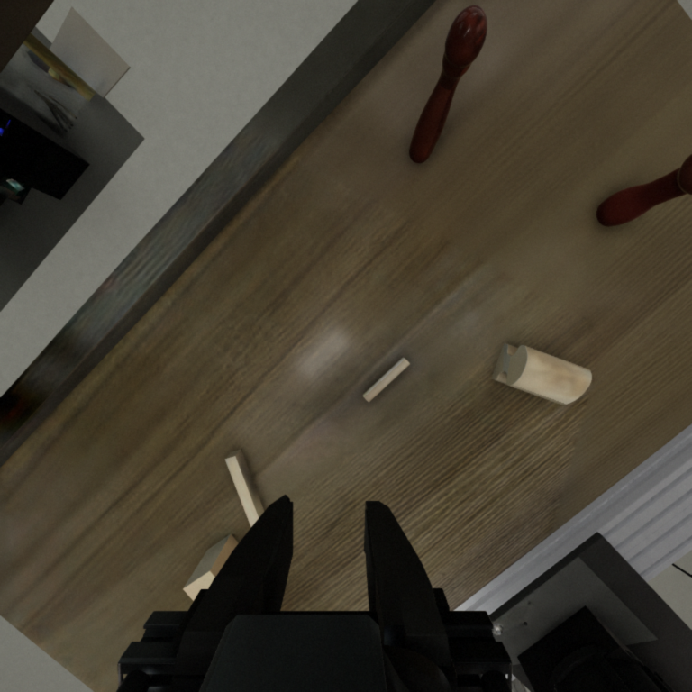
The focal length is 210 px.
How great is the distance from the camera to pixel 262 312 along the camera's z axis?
0.582 ft

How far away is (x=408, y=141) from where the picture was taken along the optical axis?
163 mm

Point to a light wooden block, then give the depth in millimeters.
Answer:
(557, 371), 150 millimeters

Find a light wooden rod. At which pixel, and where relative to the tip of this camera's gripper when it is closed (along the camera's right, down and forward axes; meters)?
(368, 395), offset (0.027, -0.042, 0.075)

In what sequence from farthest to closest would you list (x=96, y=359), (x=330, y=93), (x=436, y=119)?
(x=96, y=359) → (x=330, y=93) → (x=436, y=119)

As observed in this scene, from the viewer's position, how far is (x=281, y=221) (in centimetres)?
17.0

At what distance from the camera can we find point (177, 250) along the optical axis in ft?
0.569

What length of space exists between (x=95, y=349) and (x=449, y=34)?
0.324 metres

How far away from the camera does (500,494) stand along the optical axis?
19.1 centimetres

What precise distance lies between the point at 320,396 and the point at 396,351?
0.254ft

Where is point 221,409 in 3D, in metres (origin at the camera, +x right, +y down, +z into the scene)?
(-0.113, 0.057, 0.186)

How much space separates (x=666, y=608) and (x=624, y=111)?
0.450m

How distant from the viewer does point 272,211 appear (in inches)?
6.67

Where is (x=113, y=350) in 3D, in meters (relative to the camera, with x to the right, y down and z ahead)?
(-0.205, 0.004, 0.182)

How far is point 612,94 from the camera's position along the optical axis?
15.8 centimetres

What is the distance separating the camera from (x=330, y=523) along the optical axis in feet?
0.642

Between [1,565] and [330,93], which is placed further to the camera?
[1,565]

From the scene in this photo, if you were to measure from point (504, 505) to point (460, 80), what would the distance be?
1.175 feet

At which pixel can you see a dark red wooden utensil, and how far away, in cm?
(454, 61), 10.1 cm

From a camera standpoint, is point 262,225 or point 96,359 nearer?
point 262,225
